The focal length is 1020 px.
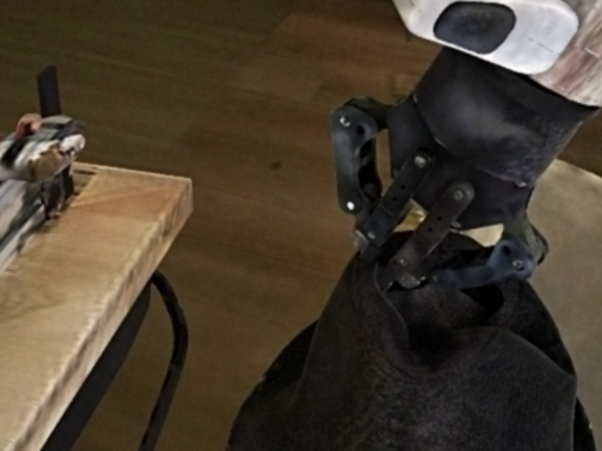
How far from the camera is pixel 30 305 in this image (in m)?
0.581

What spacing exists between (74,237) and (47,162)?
0.055m

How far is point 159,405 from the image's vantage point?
24.88 inches

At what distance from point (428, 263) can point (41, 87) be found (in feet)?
1.020

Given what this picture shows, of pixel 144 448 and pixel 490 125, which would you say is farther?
pixel 144 448

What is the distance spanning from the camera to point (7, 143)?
2.029 feet

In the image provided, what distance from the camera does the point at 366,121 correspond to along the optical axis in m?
0.515

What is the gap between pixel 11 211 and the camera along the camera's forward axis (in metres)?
0.597

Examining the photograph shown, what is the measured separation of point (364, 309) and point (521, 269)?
3.15 inches

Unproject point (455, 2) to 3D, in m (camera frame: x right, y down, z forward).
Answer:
(0.060, -0.087, 0.398)

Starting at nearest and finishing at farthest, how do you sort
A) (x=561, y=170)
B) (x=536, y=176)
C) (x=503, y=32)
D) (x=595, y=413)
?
(x=503, y=32) < (x=536, y=176) < (x=595, y=413) < (x=561, y=170)

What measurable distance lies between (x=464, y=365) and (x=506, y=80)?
0.136 m

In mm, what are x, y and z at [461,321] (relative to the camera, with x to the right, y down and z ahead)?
(96, 57, 611)

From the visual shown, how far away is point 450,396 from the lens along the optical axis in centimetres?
46.6

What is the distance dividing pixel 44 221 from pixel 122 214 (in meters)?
0.050

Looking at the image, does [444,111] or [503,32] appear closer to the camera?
[503,32]

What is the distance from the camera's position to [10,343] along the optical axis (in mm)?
552

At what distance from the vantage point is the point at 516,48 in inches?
16.35

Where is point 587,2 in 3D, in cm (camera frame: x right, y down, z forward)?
(11.3, -8.8, 40.1)

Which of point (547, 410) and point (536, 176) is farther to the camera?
point (547, 410)

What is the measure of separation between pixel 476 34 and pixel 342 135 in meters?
0.127

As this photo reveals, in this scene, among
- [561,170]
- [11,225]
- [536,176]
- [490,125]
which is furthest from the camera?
[561,170]

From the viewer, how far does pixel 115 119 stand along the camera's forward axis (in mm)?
2486
